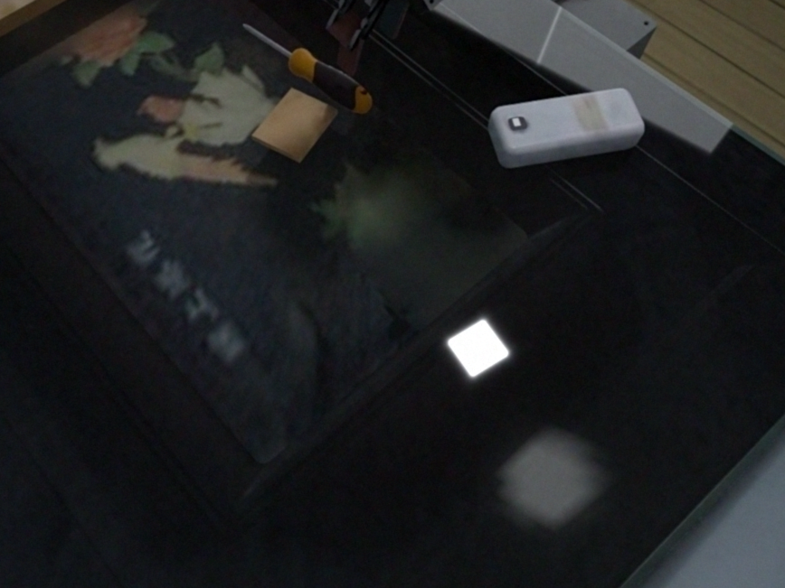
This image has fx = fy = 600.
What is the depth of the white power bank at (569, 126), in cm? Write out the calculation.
Real span ≈ 15.5 cm
Opposite edges: (492, 139), (640, 115)
Span in the image = √((640 − 492)² + (139 − 115)²) = 150 px
Distance = focal length × real span ÷ span in the image = 600 × 15.5 ÷ 150 = 62.0 cm
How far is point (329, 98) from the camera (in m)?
0.665
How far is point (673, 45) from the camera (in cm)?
181.1
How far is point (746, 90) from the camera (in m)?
1.741
